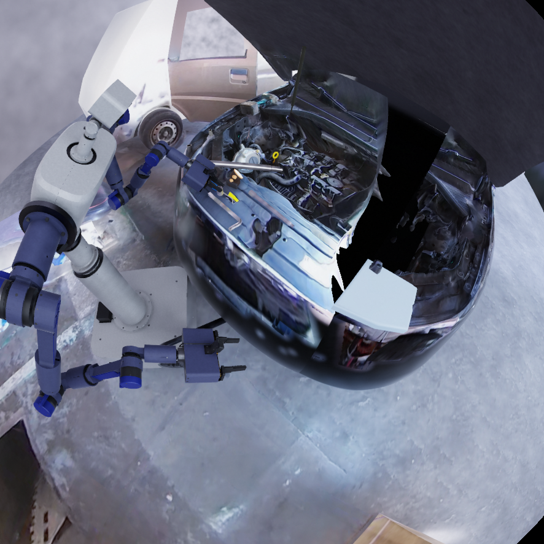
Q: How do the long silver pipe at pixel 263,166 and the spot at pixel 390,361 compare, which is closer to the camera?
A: The spot at pixel 390,361
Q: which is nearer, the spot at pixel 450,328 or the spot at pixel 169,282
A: The spot at pixel 450,328
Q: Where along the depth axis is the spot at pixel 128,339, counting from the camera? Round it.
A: 122 centimeters
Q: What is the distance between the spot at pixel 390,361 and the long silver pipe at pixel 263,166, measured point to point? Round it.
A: 107 centimeters
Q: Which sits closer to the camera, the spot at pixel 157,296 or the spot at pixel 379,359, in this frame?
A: The spot at pixel 379,359
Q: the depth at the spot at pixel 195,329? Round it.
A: 67 centimeters
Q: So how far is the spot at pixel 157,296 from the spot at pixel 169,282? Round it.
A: 11 centimeters
